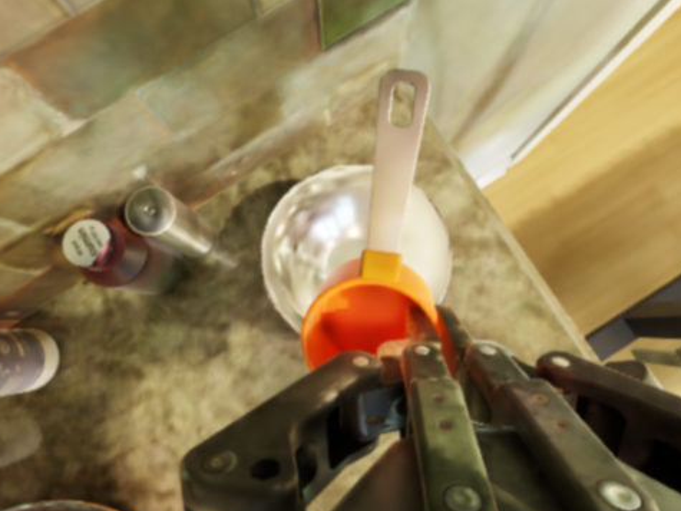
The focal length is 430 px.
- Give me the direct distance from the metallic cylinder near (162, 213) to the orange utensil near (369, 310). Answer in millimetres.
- I get 149 mm.
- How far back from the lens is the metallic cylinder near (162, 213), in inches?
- Approximately 10 in.
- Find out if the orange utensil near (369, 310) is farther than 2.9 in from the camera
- yes
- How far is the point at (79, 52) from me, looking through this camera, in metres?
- Depth: 0.17 m.
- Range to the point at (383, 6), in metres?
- 0.26 m.
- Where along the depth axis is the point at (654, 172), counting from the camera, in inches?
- Its depth is about 51 in.
